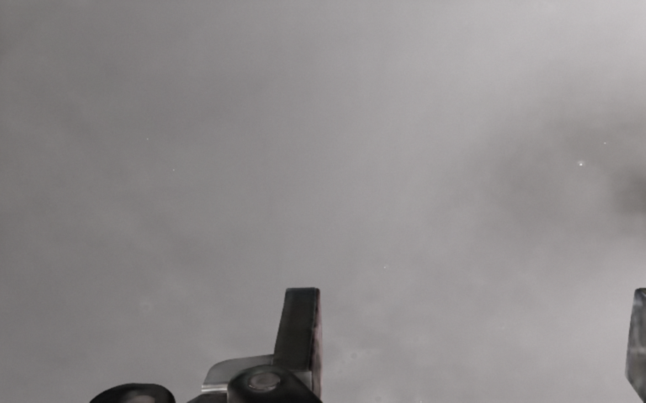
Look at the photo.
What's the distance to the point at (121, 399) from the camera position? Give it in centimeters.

The camera is 11.3 centimeters from the point at (121, 399).

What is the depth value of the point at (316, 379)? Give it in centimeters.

13.4 centimeters from the camera.

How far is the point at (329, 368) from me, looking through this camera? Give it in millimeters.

Its depth is about 360 millimeters.

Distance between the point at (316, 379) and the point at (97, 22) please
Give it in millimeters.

Around 204 millimeters, point to point.

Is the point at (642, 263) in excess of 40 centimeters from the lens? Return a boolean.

false

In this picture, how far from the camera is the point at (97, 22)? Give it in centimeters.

The camera is 29.0 centimeters from the point at (97, 22).

